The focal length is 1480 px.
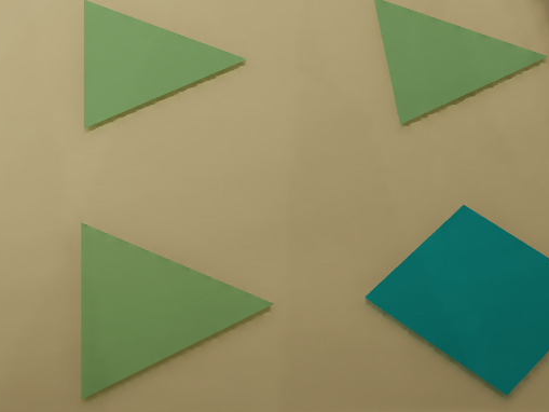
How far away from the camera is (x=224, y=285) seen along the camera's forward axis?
8.2 cm

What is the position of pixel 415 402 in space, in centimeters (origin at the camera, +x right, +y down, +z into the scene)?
(0.7, 1.0, 7.9)

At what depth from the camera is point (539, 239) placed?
3.42 inches

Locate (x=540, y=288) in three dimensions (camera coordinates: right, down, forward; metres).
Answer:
(0.015, 0.005, 0.084)

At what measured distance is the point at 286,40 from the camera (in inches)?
3.80

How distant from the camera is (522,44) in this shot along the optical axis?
0.322ft

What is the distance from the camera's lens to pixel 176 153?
0.089 m

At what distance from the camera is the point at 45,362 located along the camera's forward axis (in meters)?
0.078

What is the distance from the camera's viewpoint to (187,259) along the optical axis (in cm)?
8.4

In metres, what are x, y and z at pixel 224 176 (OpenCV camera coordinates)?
(-0.003, -0.002, 0.088)

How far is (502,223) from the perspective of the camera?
0.087 meters

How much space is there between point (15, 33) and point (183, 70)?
1.2 cm

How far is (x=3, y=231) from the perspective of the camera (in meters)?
0.084
